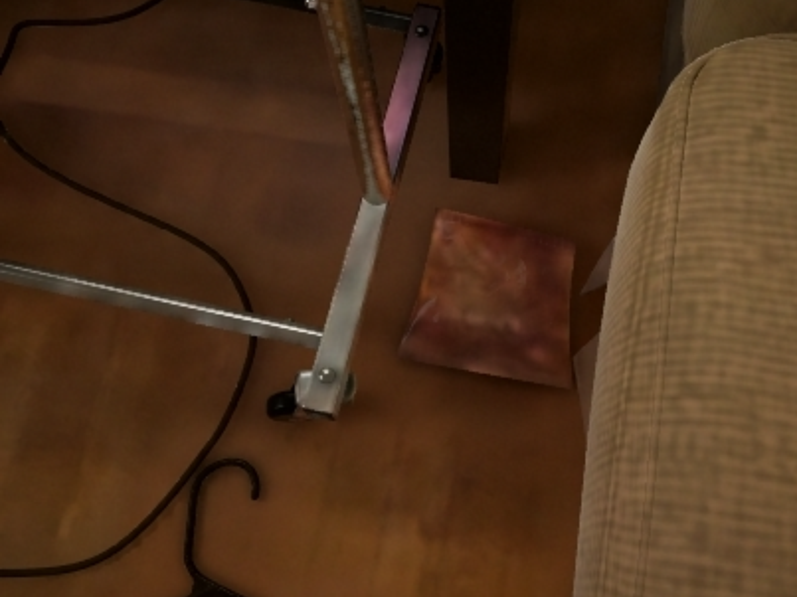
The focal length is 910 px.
The breadth of the reddish square located at x=507, y=321 is about 0.13 m.
As the crow flies, the reddish square located at x=507, y=321 to the clothes rack located at x=420, y=54 is 0.24 m.
